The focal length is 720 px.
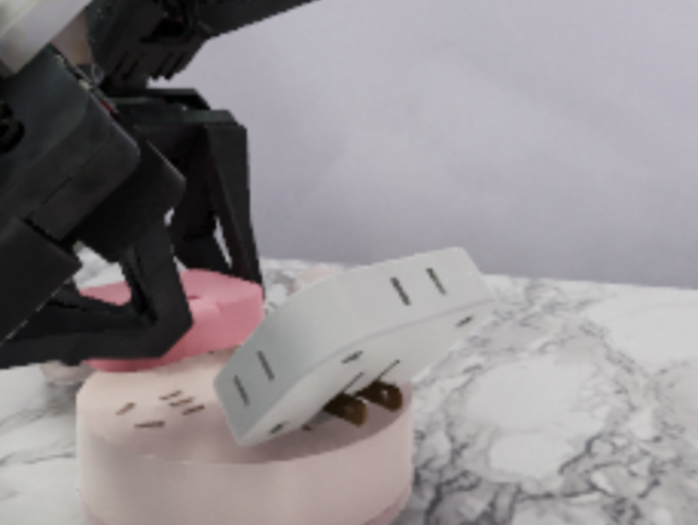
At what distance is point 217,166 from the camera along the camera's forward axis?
0.29m

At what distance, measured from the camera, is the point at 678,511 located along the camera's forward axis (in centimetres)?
21.9

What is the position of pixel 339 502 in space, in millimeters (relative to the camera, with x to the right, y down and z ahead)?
(-3, 57, 191)

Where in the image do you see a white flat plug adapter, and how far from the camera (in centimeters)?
(333, 331), 15.3 centimeters

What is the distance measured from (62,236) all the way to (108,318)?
82 mm

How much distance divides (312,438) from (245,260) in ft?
0.33

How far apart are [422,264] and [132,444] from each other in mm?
86

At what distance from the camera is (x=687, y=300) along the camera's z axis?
17.14 inches

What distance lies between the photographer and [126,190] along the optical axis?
115mm

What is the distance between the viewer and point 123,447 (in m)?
0.18

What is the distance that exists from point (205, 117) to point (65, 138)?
7.92 inches

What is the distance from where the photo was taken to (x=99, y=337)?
0.594 feet

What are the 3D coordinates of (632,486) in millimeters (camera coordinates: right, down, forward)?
(83, 63, 231)

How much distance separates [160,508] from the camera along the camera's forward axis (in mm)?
183

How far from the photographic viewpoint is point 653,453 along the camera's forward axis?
0.826 ft
